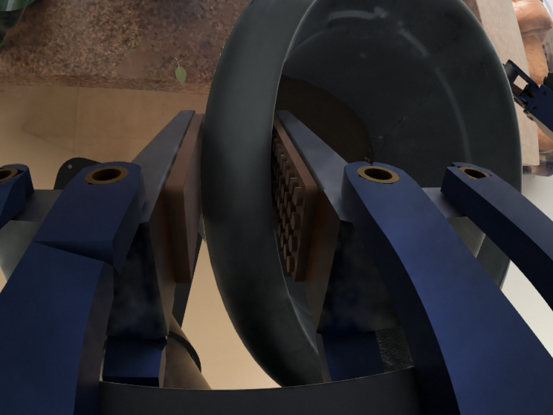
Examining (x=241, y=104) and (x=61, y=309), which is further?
(x=241, y=104)

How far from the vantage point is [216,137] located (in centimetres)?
7.6

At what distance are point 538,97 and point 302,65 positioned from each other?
0.312 metres

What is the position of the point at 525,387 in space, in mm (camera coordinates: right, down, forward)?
(16, 12, 15)

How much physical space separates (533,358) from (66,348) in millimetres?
31

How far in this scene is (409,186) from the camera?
41 mm

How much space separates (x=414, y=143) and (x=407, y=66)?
0.061 metres

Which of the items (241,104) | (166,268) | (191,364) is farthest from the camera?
(191,364)

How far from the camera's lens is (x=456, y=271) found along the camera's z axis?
0.026 metres

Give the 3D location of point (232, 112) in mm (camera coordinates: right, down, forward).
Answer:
(-10, -22, 75)

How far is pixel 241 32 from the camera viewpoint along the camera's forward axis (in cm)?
7.8

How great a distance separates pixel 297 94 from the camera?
0.208 m

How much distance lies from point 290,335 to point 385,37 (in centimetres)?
15.8

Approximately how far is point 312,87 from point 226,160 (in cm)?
16.2

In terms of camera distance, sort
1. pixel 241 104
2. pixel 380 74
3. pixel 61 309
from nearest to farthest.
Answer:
pixel 61 309, pixel 241 104, pixel 380 74

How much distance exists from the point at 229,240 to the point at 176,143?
2.5 cm

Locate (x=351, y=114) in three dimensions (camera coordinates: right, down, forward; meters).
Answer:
(0.057, -0.068, 0.235)

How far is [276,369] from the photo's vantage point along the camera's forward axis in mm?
86

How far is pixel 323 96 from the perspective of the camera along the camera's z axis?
220 millimetres

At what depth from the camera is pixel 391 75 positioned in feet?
0.639

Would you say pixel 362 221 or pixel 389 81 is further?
pixel 389 81

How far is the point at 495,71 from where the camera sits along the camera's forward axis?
156mm

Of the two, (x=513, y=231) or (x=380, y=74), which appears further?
(x=380, y=74)
